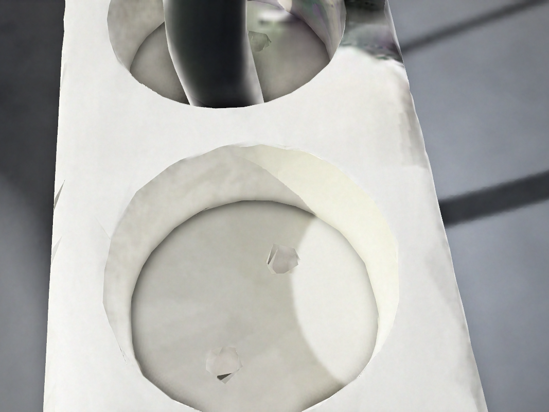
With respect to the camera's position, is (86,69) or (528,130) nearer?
(86,69)

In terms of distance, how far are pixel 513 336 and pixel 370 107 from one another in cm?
5.4

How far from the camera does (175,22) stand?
99 millimetres

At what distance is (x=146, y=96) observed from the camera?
0.332ft

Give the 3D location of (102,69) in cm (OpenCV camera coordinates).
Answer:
(-2.7, -2.1, 10.4)

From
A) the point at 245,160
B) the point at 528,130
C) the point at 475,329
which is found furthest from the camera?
the point at 528,130

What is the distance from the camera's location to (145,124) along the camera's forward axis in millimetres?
99

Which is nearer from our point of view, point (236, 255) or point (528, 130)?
point (236, 255)

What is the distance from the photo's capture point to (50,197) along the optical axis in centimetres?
13.6

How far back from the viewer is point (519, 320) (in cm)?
12.5

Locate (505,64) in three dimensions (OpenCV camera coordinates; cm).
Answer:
(5.2, -3.2, 15.2)

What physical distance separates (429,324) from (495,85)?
82 millimetres

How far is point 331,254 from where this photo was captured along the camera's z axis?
10.8cm

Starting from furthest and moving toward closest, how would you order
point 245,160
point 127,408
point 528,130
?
point 528,130
point 245,160
point 127,408

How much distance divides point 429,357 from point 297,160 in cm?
3.4

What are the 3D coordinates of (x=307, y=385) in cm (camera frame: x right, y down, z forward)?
(0.5, 2.6, 9.9)

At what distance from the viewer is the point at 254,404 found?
9.8cm

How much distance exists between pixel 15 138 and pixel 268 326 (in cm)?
7.5

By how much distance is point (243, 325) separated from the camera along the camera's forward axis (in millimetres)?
103

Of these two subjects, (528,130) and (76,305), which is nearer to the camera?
(76,305)

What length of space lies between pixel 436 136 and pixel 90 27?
75 mm

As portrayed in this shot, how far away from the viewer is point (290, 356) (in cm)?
10.1

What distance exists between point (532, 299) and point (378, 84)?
5.4 cm
